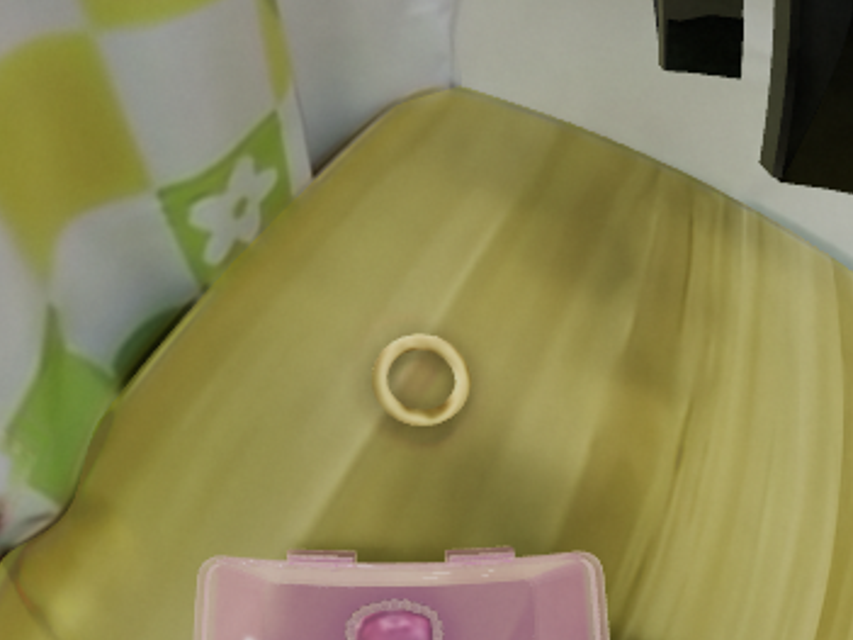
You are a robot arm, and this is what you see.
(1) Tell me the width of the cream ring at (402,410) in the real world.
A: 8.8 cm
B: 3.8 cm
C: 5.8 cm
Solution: B: 3.8 cm
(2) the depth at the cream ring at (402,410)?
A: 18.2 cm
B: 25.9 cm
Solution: A: 18.2 cm
